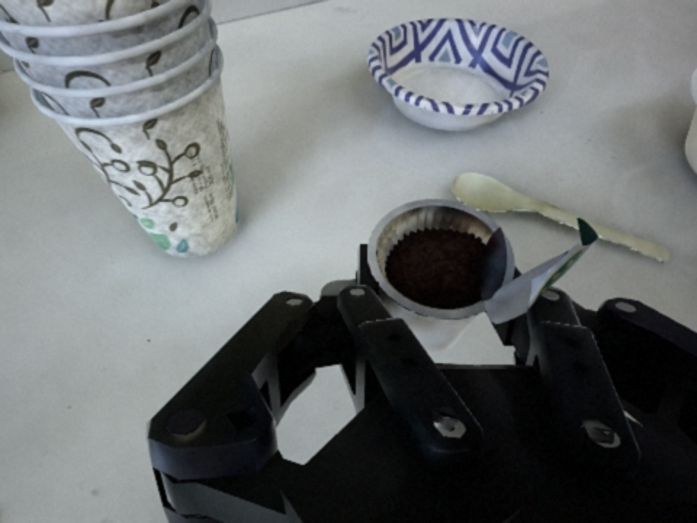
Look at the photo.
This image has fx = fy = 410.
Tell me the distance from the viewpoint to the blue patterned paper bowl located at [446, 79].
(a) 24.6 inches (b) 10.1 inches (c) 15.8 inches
(c)
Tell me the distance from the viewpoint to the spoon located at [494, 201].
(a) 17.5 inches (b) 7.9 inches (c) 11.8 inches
(c)
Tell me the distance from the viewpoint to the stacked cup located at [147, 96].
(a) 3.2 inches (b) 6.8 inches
(b)
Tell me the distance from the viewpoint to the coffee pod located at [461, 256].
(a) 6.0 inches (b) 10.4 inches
(a)
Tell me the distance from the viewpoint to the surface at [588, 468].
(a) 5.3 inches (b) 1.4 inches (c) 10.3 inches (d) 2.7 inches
(d)
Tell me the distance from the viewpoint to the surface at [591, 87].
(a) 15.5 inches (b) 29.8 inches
(a)
